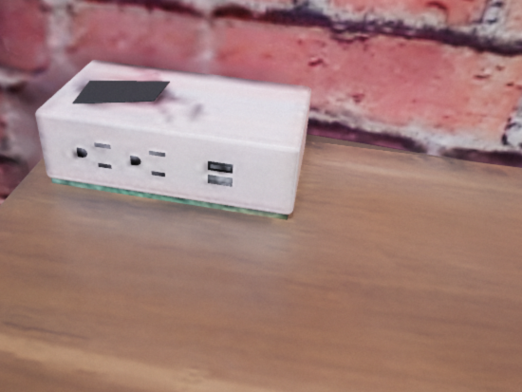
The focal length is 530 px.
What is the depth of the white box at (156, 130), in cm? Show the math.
Actual span ≈ 14.0 cm
Edge pixels: (36, 112), (303, 154)
Span in the image = sqrt((303 - 36)^2 + (154 - 112)^2) = 270 px
Depth = focal length * actual span / span in the image = 530 * 14.0 / 270 = 27.5 cm
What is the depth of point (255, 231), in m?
0.274
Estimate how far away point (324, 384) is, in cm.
20.5
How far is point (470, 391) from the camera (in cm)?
20.5
